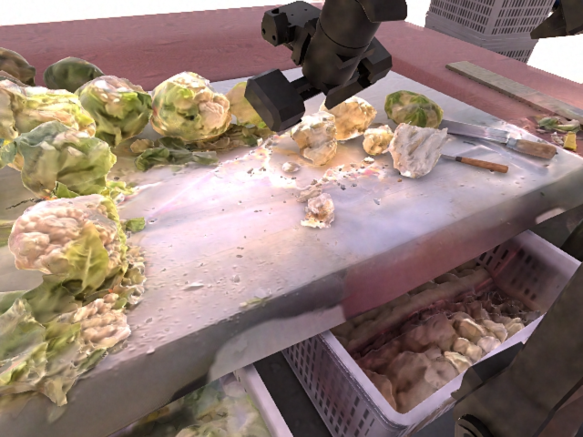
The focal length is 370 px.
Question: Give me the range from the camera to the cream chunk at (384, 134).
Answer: 84.0 cm

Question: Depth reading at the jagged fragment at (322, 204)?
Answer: 65.4 cm

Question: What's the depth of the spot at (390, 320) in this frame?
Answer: 73.0 cm

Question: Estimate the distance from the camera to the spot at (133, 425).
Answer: 48.1 cm

